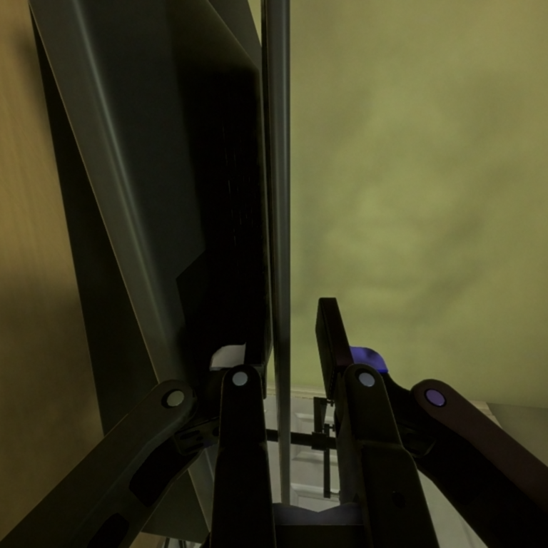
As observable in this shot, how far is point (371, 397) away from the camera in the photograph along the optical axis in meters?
0.072

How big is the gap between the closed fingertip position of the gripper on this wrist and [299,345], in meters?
1.442

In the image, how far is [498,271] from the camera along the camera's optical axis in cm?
111.4

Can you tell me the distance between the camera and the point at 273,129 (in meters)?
0.068

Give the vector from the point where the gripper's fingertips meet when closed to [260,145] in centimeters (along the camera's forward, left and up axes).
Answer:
(13.8, 2.2, 15.2)

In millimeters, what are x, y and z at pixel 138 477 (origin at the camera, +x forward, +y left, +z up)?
(73, 39, -59)

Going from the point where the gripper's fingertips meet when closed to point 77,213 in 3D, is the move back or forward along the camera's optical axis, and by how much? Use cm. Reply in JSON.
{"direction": "forward", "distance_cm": 3.8}

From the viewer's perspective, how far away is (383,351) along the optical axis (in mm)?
1428

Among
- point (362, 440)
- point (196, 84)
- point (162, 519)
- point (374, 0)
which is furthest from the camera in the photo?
point (374, 0)

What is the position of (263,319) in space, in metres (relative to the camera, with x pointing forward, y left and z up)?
(0.103, 0.004, -0.018)

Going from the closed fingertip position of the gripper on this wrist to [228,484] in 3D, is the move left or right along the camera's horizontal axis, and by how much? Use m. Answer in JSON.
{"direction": "left", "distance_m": 0.018}

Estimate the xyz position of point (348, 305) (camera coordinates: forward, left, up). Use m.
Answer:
(1.312, -0.388, -0.165)

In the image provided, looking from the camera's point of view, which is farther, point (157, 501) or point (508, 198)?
point (508, 198)

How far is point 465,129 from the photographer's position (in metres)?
0.886

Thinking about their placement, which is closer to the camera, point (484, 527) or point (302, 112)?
point (484, 527)

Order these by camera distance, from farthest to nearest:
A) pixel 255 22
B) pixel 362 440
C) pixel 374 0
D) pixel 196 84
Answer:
pixel 255 22 → pixel 374 0 → pixel 196 84 → pixel 362 440

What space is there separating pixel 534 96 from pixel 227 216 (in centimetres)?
121.7

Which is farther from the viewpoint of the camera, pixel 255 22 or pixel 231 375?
pixel 255 22

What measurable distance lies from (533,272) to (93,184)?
155.8 centimetres

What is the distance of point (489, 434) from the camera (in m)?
0.063

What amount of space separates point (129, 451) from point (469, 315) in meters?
1.551

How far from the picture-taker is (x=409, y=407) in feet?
0.245

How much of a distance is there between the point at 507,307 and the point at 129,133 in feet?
5.290

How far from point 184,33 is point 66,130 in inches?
3.87

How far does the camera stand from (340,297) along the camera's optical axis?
4.246 ft

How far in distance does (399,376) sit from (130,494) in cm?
173.4

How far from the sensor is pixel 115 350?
0.588 ft
